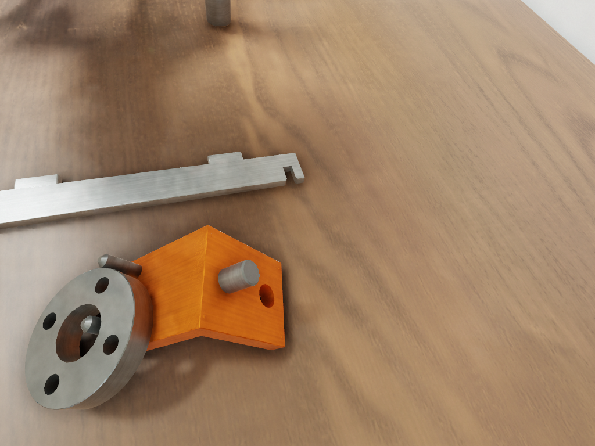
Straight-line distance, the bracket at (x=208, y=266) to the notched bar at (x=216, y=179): 8 cm.
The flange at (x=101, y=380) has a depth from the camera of 11 cm.
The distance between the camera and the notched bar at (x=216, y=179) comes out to 19 cm.
